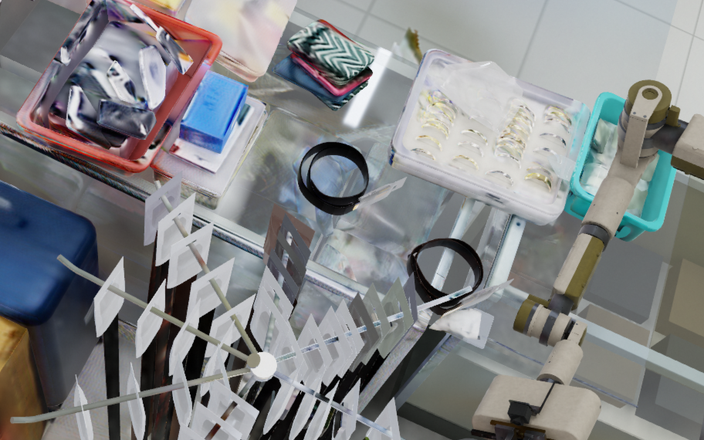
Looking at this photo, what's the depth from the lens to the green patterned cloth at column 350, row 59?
About 2.1 m
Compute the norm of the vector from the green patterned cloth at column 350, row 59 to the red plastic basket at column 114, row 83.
About 0.5 m
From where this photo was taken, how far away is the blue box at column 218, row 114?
About 1.9 m
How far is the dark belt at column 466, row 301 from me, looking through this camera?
About 1.9 m
